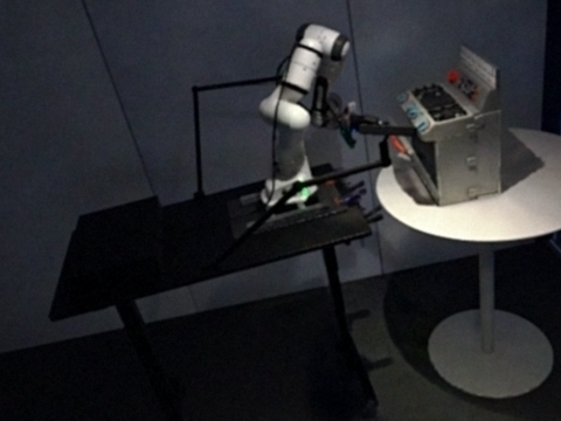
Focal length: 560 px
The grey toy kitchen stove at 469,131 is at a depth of 2.09 m.
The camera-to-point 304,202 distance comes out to 2.24 m.
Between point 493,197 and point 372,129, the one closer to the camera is point 372,129.
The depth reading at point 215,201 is 2.48 m.
